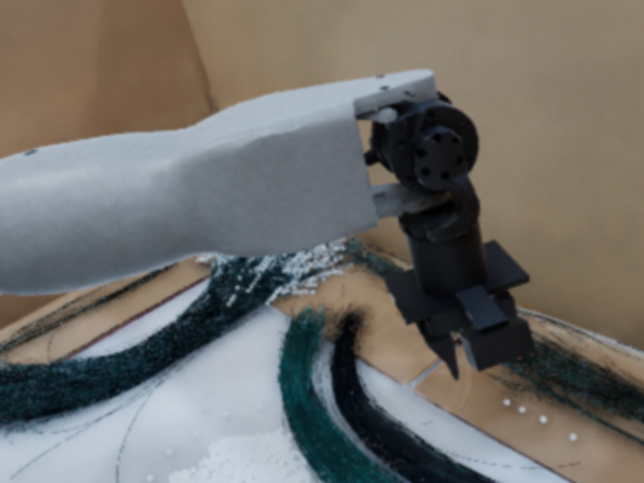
the surface at (569, 0) depth (from camera)	49.1 cm.
the surface at (217, 140) depth (from camera)	38.3 cm.
the surface at (279, 295) depth (from camera)	83.0 cm.
the surface at (97, 13) depth (from camera)	93.5 cm.
